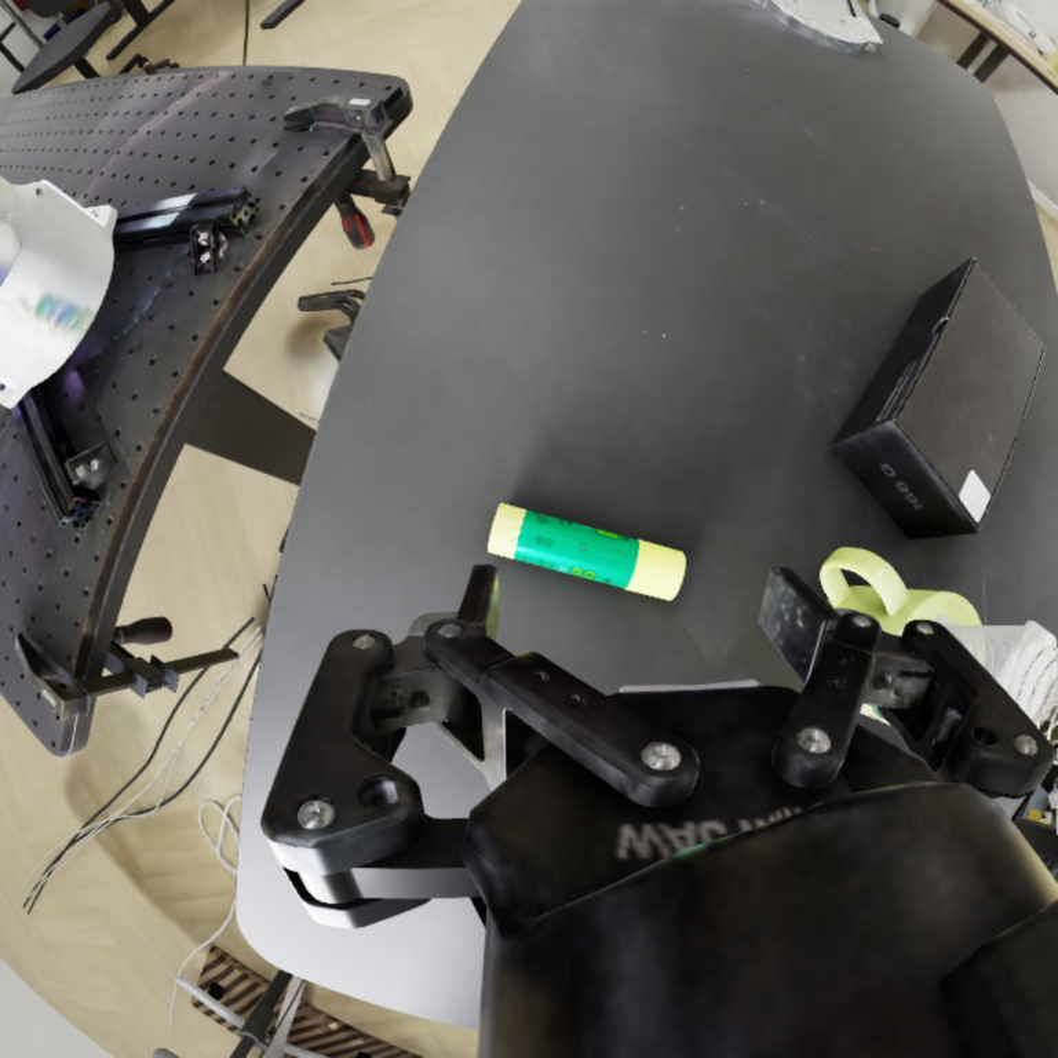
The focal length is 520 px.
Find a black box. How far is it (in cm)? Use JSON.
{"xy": [949, 389], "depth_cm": 25.1}
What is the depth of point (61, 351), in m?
0.26
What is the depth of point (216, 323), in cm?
31.0
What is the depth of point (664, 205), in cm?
34.0
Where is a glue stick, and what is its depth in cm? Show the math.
Position in the image: (513, 540)
Edges: (492, 526), (636, 565)
Apparent size = sqrt((636 - 492)**2 + (565 - 526)**2) = 149 px
Real size ~ 8.5 cm
Depth = focal length * real size / apparent size = 520 * 8.5 / 149 = 29.7 cm
